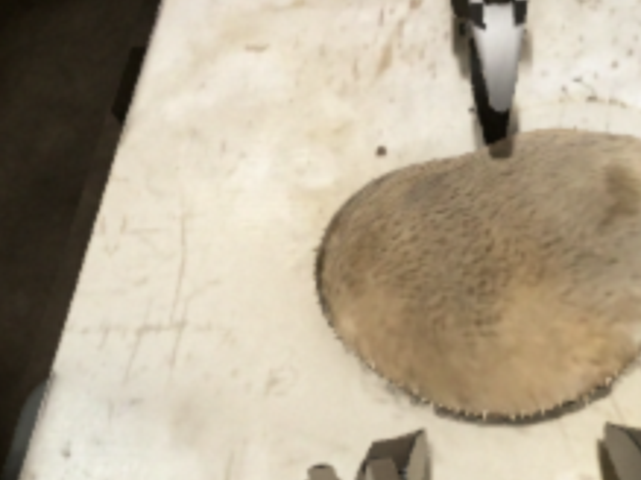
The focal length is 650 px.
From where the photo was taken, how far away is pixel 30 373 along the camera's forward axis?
1268mm

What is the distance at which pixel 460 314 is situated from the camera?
0.236 meters

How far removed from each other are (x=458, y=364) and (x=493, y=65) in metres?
0.108

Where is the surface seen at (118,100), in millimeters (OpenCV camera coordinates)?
(-316, -239, 1243)

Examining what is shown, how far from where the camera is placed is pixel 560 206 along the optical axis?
0.233 meters

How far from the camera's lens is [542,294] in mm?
225

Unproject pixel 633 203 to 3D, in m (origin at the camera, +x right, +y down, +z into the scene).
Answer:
(0.121, -0.014, 0.223)

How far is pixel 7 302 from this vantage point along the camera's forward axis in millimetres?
1352

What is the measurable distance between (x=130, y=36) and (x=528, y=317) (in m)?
1.558

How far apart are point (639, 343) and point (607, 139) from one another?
0.303 feet

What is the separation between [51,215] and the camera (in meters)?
1.429

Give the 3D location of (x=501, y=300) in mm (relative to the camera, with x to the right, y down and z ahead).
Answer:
(72, 23, 232)

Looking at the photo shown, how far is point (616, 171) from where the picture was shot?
23.1 cm

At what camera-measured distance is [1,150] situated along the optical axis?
1.543m

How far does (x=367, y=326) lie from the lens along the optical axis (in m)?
0.251
